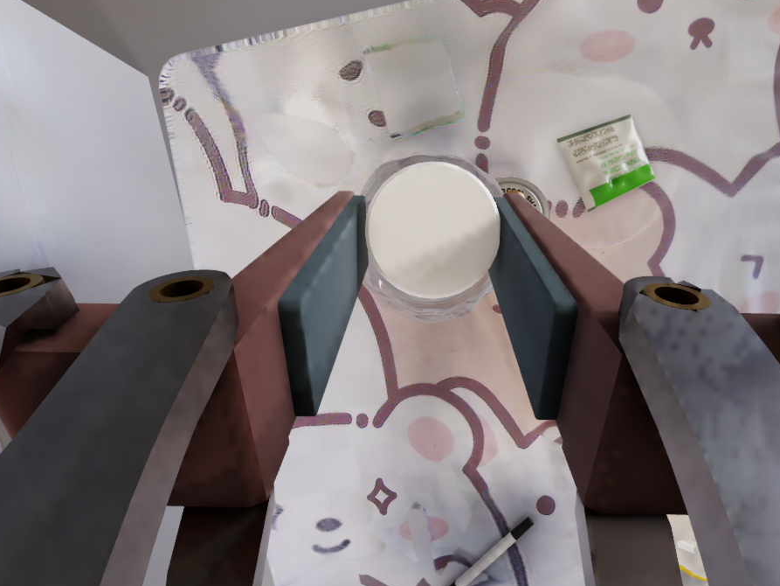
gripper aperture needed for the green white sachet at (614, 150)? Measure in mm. 69
